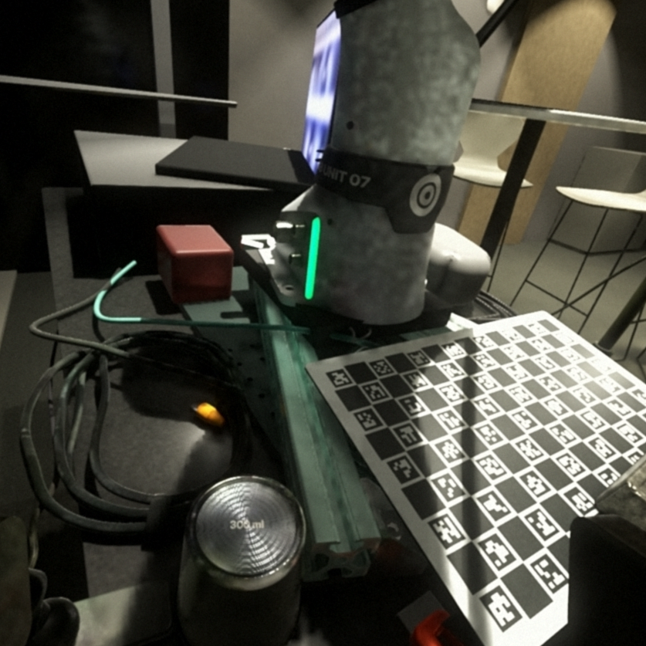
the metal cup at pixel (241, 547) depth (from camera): 171 mm
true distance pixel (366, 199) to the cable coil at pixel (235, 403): 201 mm
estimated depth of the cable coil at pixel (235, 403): 318 mm
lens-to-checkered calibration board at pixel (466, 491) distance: 239 mm
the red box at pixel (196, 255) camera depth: 440 mm
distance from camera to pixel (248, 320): 456 mm
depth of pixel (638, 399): 354 mm
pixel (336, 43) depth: 548 mm
